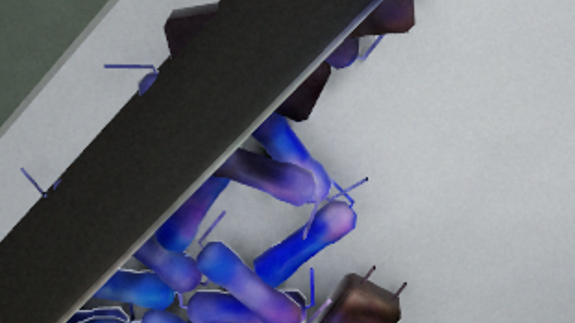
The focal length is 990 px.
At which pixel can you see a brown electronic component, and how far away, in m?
(357, 311), 0.147 m

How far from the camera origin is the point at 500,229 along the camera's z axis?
0.144m

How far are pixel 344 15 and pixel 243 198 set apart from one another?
2.69 inches

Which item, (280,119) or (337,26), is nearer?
(337,26)

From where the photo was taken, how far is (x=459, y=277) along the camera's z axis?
0.487 ft

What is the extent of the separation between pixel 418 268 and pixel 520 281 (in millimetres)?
16

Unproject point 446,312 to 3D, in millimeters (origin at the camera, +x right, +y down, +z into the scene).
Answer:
(24, 23, 151)

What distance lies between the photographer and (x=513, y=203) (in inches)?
5.60

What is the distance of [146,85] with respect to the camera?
5.16 inches

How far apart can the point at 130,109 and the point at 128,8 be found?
0.52 inches

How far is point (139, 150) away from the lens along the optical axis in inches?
4.31

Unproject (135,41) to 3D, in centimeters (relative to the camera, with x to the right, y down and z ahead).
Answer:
(-2.0, -1.6, 13.4)

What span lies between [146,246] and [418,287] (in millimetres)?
41

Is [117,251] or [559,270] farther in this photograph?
[559,270]

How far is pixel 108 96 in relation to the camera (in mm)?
137

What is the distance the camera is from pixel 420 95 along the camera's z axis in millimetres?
135

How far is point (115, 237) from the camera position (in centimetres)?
9.3
